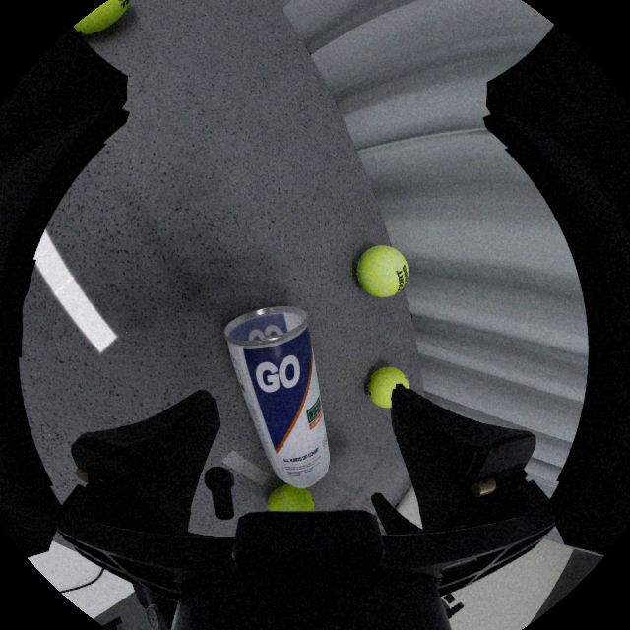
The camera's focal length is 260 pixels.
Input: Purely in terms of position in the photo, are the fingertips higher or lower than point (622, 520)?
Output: higher
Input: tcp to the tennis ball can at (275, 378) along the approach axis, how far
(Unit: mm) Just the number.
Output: 77
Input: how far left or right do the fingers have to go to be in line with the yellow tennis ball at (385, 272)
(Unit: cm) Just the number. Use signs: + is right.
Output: 9.5
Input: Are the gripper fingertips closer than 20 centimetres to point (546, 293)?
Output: nope
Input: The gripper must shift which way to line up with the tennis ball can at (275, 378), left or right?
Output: left
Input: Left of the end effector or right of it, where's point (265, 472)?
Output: left
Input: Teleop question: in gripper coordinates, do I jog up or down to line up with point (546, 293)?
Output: up
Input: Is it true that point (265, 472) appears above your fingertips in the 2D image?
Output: nope
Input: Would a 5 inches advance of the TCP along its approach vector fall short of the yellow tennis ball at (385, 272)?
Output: yep
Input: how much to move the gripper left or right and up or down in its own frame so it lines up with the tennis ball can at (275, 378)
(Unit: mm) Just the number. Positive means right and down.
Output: [-23, 24]
